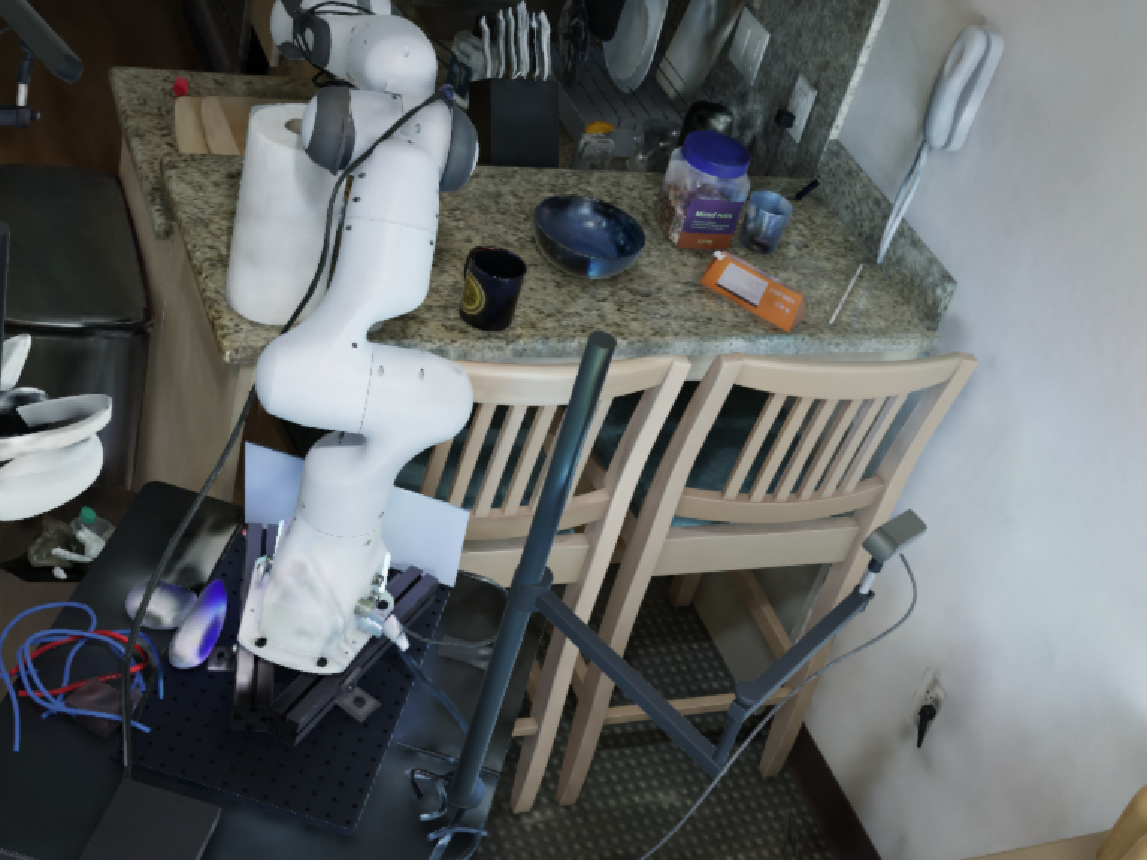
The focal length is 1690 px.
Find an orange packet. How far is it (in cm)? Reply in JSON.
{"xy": [745, 282], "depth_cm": 277.2}
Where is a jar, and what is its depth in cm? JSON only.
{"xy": [710, 205], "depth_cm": 280.3}
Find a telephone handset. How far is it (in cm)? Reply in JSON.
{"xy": [973, 41], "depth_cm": 268.1}
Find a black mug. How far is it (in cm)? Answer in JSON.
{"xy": [501, 279], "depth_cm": 245.0}
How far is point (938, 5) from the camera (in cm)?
284.6
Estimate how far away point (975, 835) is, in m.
2.845
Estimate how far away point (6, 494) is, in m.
1.729
